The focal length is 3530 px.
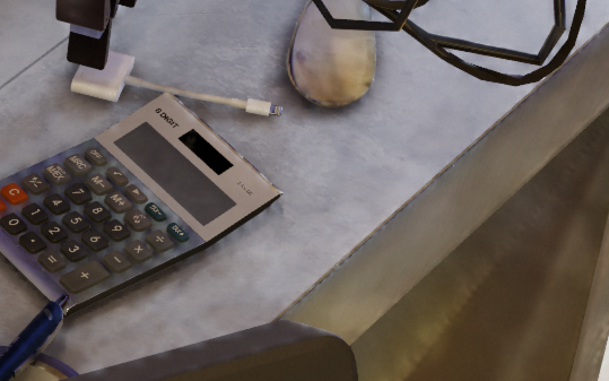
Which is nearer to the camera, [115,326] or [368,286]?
[115,326]

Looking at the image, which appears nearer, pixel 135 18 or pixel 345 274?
pixel 345 274

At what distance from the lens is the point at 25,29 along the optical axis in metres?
1.991

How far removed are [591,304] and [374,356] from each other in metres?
0.197

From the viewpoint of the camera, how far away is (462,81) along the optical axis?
200.4 cm

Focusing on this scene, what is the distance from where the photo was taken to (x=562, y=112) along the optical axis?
6.794 ft

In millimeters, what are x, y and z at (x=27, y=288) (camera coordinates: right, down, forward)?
(-143, 51, 1828)

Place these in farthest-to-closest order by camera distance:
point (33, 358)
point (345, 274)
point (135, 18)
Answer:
point (135, 18)
point (345, 274)
point (33, 358)

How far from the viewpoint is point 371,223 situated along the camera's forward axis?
1901 mm

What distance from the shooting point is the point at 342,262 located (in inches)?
74.01

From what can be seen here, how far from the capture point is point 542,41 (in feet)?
6.700

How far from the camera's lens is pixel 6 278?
1832 mm

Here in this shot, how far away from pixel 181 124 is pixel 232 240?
0.241 feet

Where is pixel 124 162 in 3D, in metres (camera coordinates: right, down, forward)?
(-0.096, -0.015, 1.890)

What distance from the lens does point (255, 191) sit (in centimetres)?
187.1

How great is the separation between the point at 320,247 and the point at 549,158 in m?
0.257

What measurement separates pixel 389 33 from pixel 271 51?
0.073 m
